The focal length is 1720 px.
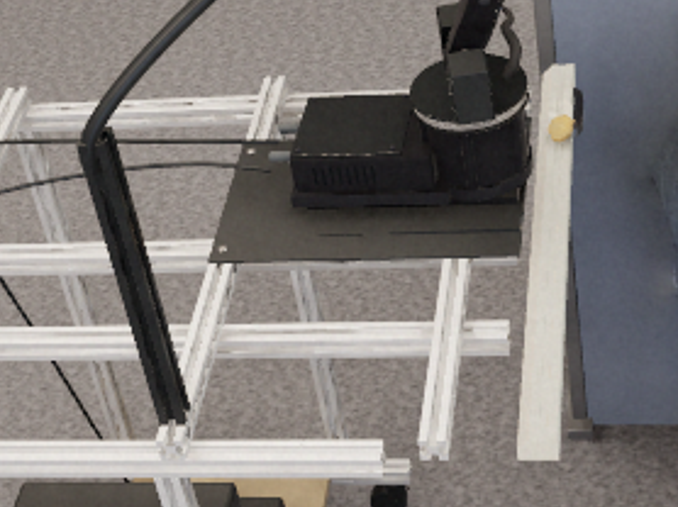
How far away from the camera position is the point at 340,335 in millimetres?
1352

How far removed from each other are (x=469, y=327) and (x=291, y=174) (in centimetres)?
23.8

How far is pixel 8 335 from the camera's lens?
4.651 feet

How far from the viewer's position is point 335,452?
1.266 metres

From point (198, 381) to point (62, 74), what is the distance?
5.114ft

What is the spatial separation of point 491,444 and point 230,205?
683mm

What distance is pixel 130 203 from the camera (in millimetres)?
1155

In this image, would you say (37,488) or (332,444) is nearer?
(332,444)

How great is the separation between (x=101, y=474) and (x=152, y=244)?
0.804 feet

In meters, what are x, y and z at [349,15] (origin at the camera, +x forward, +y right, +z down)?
(2.786, 0.018, -0.388)

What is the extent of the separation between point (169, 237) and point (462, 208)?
41.83 inches

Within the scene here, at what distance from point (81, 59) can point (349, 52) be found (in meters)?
0.450

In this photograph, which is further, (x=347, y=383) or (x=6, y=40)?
(x=6, y=40)

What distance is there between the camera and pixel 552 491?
1961 millimetres

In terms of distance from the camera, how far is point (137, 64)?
43.03 inches

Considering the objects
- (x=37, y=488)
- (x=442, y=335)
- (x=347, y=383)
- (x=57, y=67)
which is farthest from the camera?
(x=57, y=67)

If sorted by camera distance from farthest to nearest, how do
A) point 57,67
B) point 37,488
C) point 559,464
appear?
point 57,67
point 559,464
point 37,488

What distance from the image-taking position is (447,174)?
4.588ft

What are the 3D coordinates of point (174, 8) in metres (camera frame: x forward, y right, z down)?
(2.884, -0.279, -0.414)

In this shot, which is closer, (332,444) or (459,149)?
(332,444)

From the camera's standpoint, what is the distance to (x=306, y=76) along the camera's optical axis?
8.758 ft

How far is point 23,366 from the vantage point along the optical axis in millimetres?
2254

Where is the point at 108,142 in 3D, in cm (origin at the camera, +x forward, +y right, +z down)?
(112.4, -15.1, -7.3)
